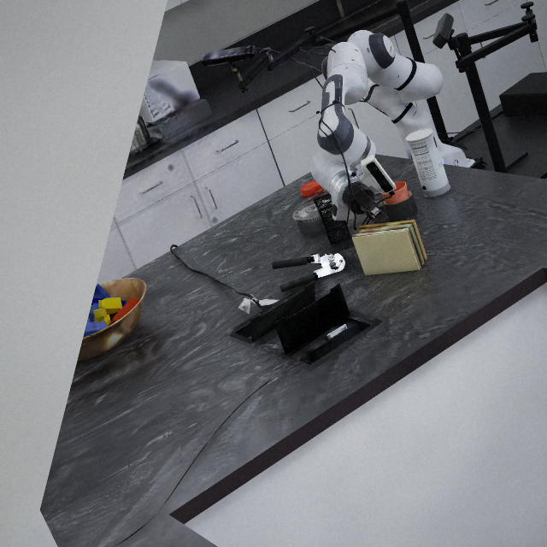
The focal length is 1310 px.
distance camera the white round tub near (432, 178)
Reply in plain English.
Answer: I'd say 12.0 feet.
How far off is the black box near (341, 333) from the dark grey tape roll near (408, 211)? Reply in plain English.
Answer: They're about 2.0 feet apart.
Longest visible extent of the white round tub near (432, 178)? Reply in plain English.
Answer: I'd guess 0.6 feet.
From the camera, how far is the light wooden box near (394, 251)? Reply in plain English.
Answer: Looks like 10.7 feet.
How far off is the dark grey tape roll near (408, 211) from whoever took this picture? Reply in plain English.
Answer: 11.8 feet, roughly.
